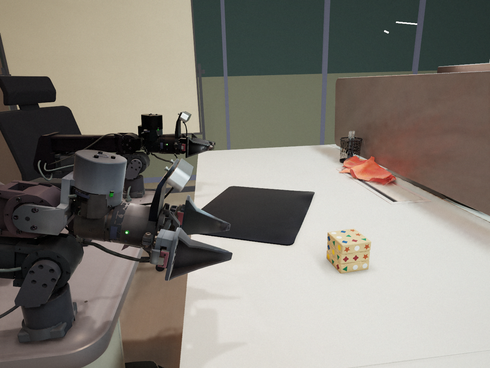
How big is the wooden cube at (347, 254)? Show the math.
Physical size ~ 8.2 cm
Edges: (347, 272), (349, 229)
Apparent size = sqrt((349 - 347)**2 + (272 - 229)**2) = 43 px
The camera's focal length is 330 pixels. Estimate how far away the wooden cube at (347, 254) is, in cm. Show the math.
Depth = focal length * physical size / apparent size = 330 * 8.2 / 43 = 62.9 cm
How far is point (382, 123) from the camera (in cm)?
119.5
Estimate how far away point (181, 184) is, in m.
0.401
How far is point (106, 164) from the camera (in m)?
0.398
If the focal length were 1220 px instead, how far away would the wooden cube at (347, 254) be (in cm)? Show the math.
Depth = focal length * physical size / apparent size = 1220 * 8.2 / 43 = 232.7 cm
